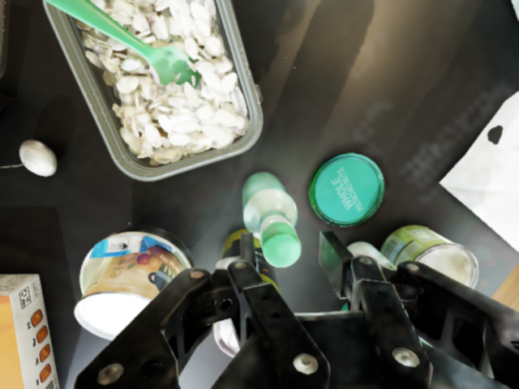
Of the green round lid seen at <345, 198> and the green spoon seen at <165, 72>, which one is farther from the camera? Answer in a sentence. Answer: Comparing the green spoon seen at <165, 72> with the green round lid seen at <345, 198>, the object at greater depth is the green round lid.
How wide do my fingers need to spread to hold the green round lid seen at <345, 198>? Answer in a sentence. Answer: A gripper closing on the green round lid seen at <345, 198> needs an opening of about 9.1 centimetres.
Camera distance of the green bottle seen at <268, 198>? Answer in a sentence. Answer: The distance from the camera to the green bottle seen at <268, 198> is 22.7 centimetres.
